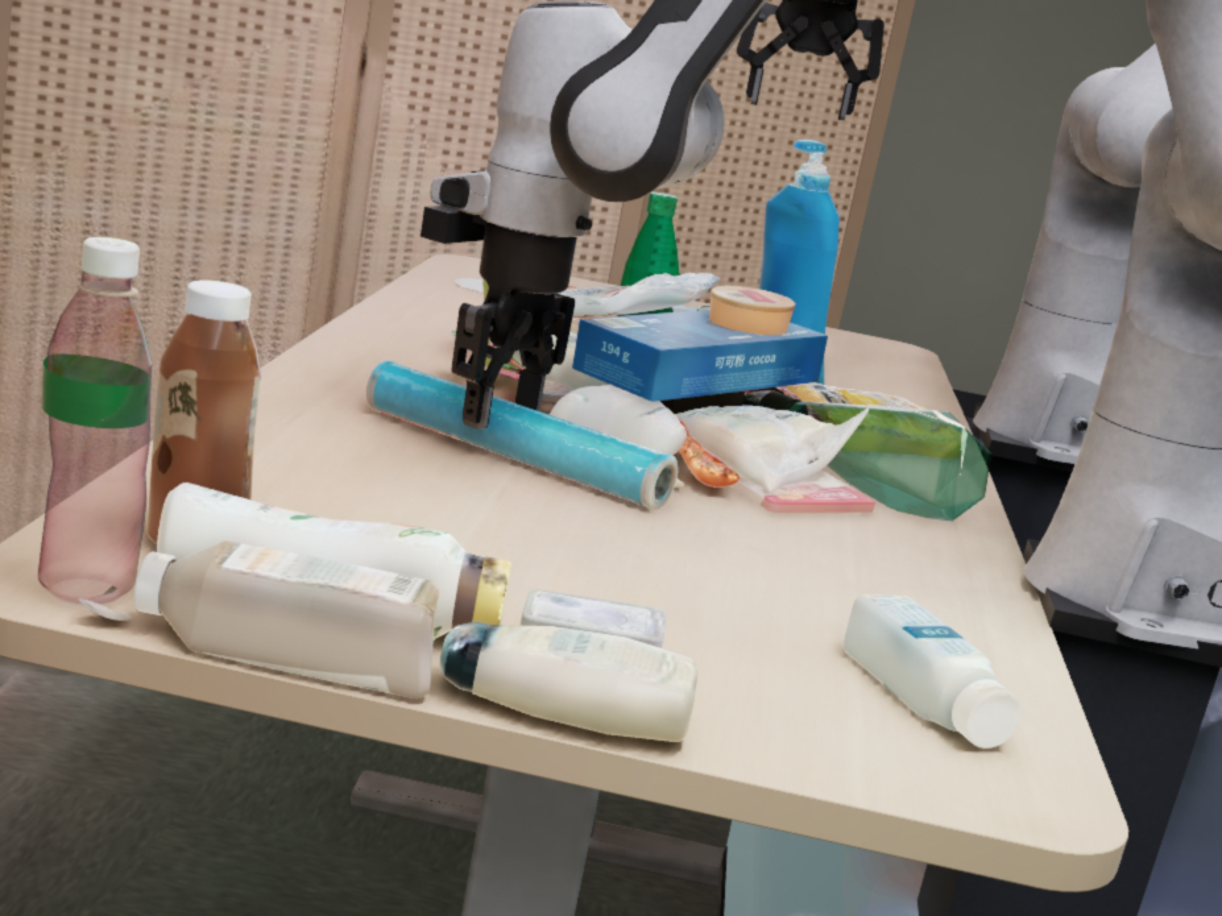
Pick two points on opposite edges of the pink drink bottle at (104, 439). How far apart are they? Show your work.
Real span ≈ 5.5 cm
Opposite edges: (50, 438), (150, 440)
Span in pixels = √((150 − 50)² + (440 − 438)²) = 100 px
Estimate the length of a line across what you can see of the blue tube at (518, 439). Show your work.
Real span ≈ 4.5 cm
Opposite edges: (512, 459), (529, 408)
Span in pixels = √((529 − 512)² + (459 − 408)²) = 54 px
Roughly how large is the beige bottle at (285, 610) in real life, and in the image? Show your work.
Real span ≈ 15.9 cm
Opposite edges: (161, 585), (433, 641)
Span in pixels = √((433 − 161)² + (641 − 585)²) = 278 px
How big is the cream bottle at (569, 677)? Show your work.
Real span ≈ 12.1 cm
Opposite edges: (477, 662), (694, 698)
Span in pixels = √((694 − 477)² + (698 − 662)²) = 220 px
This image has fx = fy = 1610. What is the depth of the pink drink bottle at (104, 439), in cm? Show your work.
Distance from the camera = focal length × real span / span in pixels = 1610 × 5.5 / 100 = 88.5 cm
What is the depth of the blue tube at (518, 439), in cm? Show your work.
Distance from the camera = focal length × real span / span in pixels = 1610 × 4.5 / 54 = 134.2 cm
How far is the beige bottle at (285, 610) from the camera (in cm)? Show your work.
Distance from the camera = focal length × real span / span in pixels = 1610 × 15.9 / 278 = 92.1 cm
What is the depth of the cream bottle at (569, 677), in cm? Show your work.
Distance from the camera = focal length × real span / span in pixels = 1610 × 12.1 / 220 = 88.5 cm
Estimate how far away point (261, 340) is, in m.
2.326
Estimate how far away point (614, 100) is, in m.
1.135
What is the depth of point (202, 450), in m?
1.002
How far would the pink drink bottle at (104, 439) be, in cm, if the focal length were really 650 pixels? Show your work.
Distance from the camera = focal length × real span / span in pixels = 650 × 5.5 / 100 = 35.8 cm
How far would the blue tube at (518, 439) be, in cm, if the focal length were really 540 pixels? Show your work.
Distance from the camera = focal length × real span / span in pixels = 540 × 4.5 / 54 = 45.0 cm
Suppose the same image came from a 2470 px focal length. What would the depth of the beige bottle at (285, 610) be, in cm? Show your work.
Distance from the camera = focal length × real span / span in pixels = 2470 × 15.9 / 278 = 141.3 cm
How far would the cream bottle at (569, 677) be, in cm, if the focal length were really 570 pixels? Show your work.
Distance from the camera = focal length × real span / span in pixels = 570 × 12.1 / 220 = 31.4 cm
